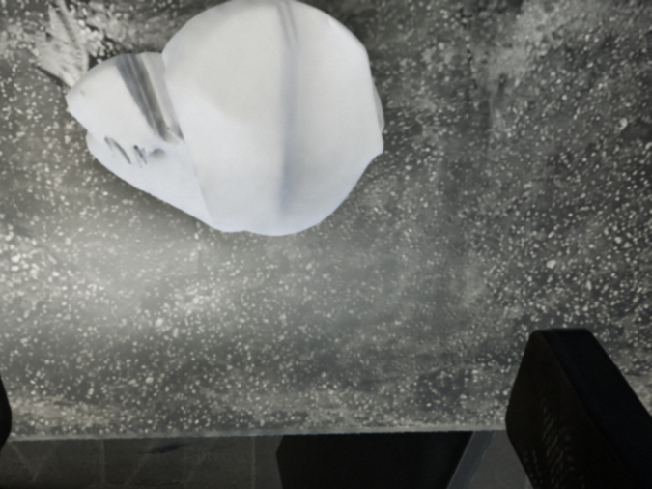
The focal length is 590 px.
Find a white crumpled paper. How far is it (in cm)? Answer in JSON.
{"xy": [310, 124], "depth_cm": 18.6}
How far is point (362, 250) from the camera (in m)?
0.315
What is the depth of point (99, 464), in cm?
123.2
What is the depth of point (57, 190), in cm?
29.4
